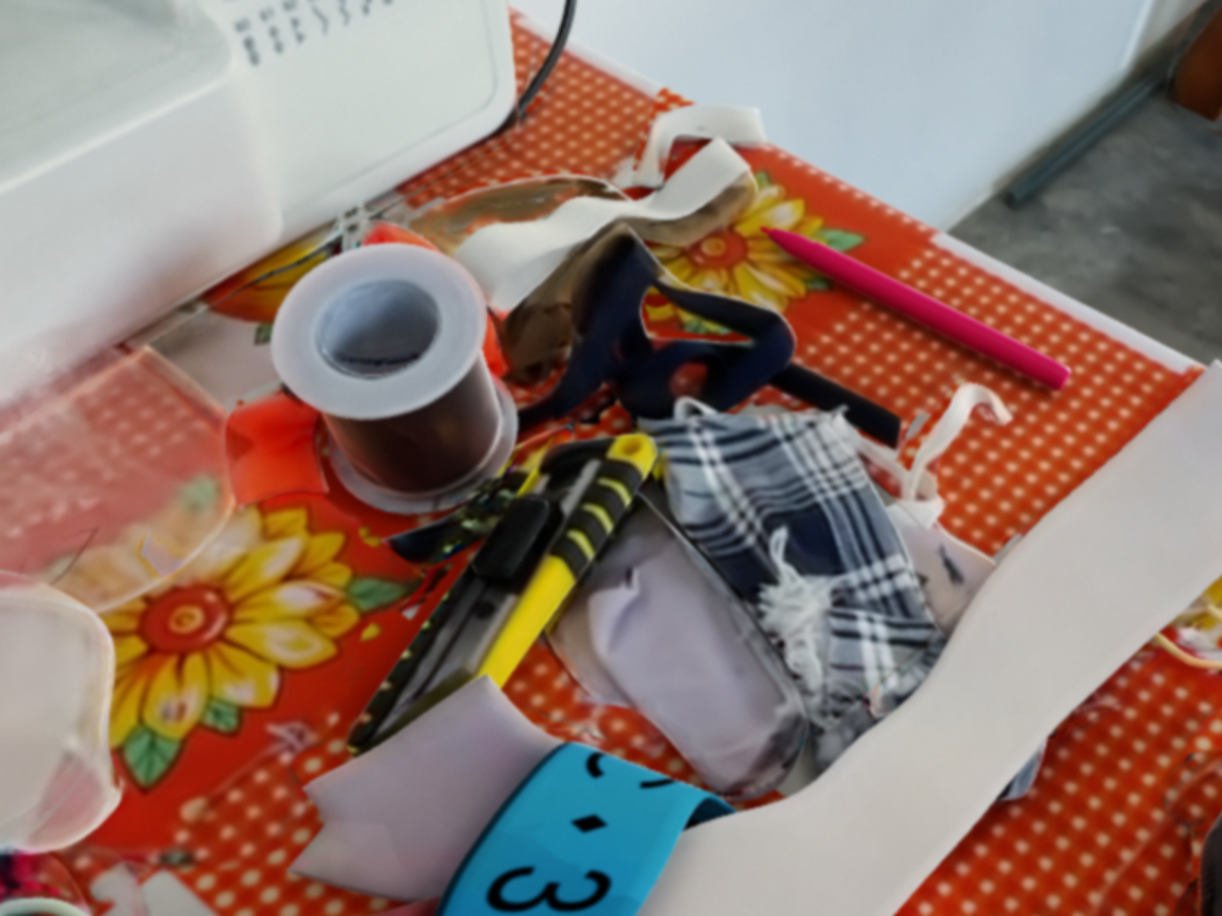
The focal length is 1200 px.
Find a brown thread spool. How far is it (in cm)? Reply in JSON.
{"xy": [415, 370], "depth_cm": 32.9}
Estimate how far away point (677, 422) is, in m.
0.387
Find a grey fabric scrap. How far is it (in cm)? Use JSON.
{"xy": [635, 630], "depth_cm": 34.5}
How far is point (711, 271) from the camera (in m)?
0.445
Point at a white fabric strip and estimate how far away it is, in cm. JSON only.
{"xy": [804, 874], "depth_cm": 28.2}
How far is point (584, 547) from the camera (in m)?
0.350
